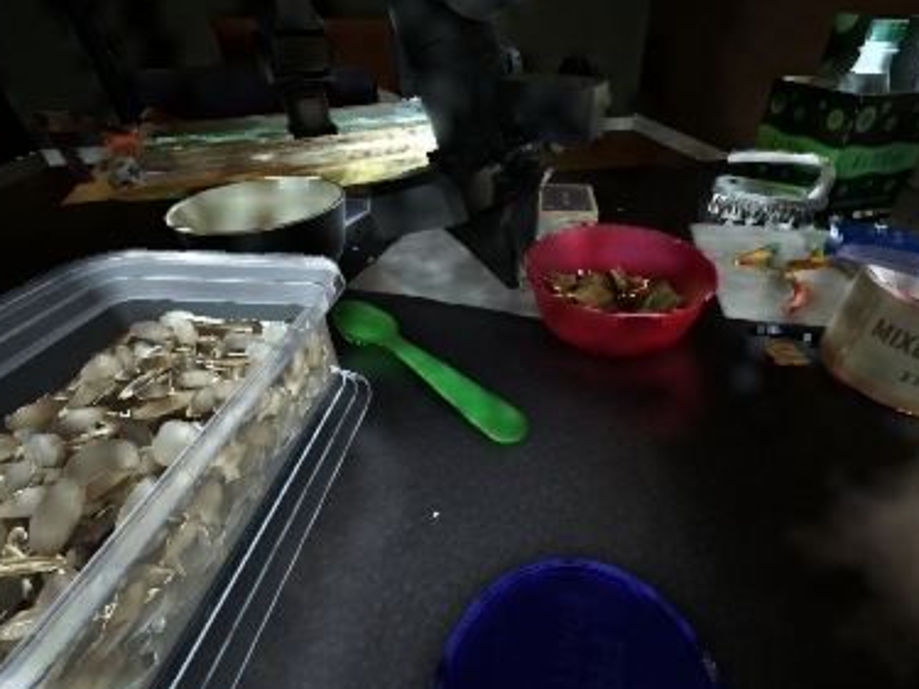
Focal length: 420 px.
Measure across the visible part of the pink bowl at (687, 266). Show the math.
Physical span ≈ 11.3 cm
Edge pixels: (532, 290), (714, 290)
Span in the image = 714 − 532 = 182 px
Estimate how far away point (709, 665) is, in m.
0.133
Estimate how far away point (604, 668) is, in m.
0.134
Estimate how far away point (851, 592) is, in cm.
15.7
